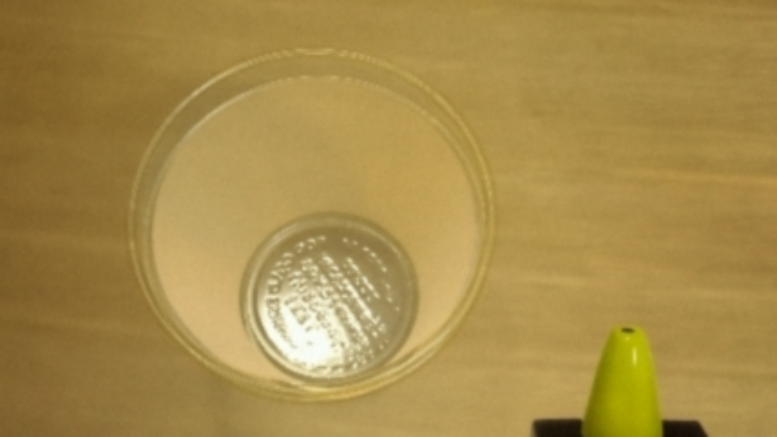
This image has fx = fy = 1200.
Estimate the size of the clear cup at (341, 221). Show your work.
True size: about 9.3 cm
Endpoints: (124, 221), (497, 221)
Size in pixels = 497 - 124 = 373 px
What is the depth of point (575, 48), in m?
0.409
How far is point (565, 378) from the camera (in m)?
0.373
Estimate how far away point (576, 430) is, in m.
0.161
